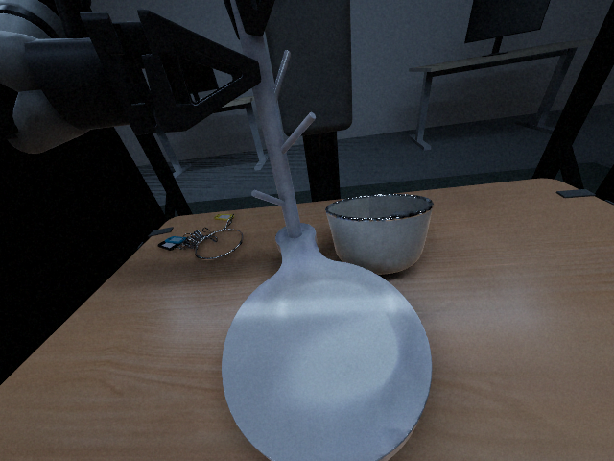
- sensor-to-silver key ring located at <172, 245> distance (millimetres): 418
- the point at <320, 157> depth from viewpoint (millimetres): 684
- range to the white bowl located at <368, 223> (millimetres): 241
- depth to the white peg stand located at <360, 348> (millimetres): 177
